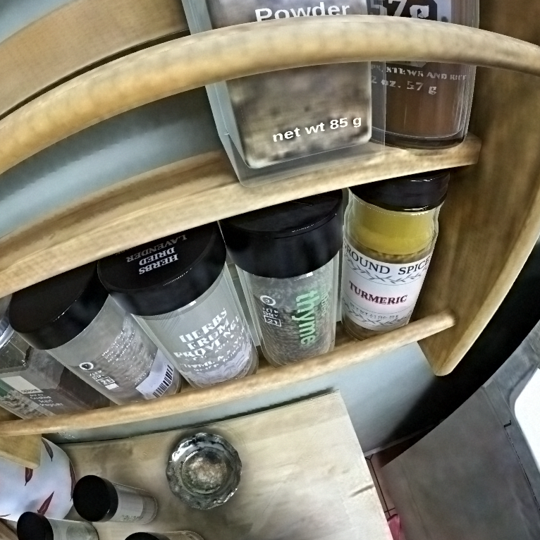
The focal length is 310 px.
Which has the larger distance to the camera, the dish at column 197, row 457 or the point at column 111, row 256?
dish at column 197, row 457
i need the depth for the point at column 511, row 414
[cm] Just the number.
28.7
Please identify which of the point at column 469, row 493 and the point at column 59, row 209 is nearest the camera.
point at column 59, row 209
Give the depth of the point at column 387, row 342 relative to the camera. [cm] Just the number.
13.7
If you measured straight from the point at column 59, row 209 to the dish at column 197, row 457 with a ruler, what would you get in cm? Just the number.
33.2
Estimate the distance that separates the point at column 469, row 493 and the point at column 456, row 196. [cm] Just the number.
59.7
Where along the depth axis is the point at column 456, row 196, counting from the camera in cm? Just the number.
11.8
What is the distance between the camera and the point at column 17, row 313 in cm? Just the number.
9.8
